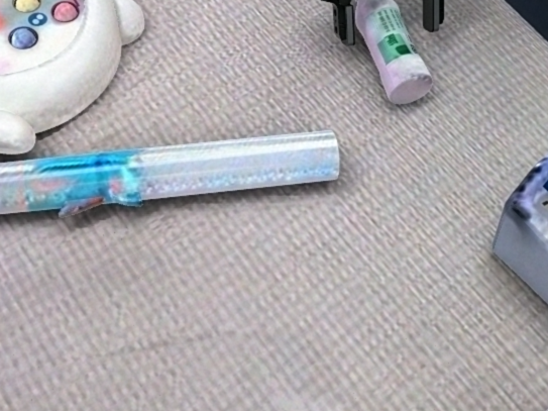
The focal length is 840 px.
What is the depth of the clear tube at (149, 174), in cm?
69.2
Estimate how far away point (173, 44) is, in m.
0.795
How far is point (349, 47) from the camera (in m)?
0.807
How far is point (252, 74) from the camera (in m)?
0.784
